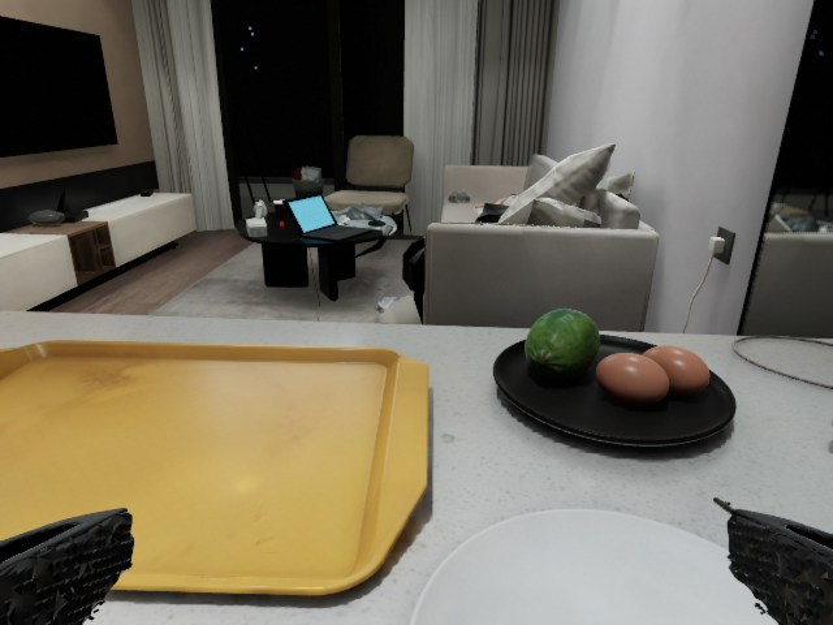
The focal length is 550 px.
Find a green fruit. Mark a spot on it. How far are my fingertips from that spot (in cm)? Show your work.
Where the fingertips would meet: pixel (429, 561), depth ≈ 9.6 cm
Green fruit: pixel (569, 349), depth ≈ 47.7 cm
Forward = object depth − fingertip depth = 47.7 − 9.6 = 38.1 cm
Right of the fingertips ≈ 12.9 cm
Down from the fingertips ≈ -1.1 cm
Distance = √(forward² + right² + down²) = √(38.1² + 12.9² + (-1.1)²) = 40.2 cm
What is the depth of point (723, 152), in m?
1.564
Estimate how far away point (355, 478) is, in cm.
38.2
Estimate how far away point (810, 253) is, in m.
1.162
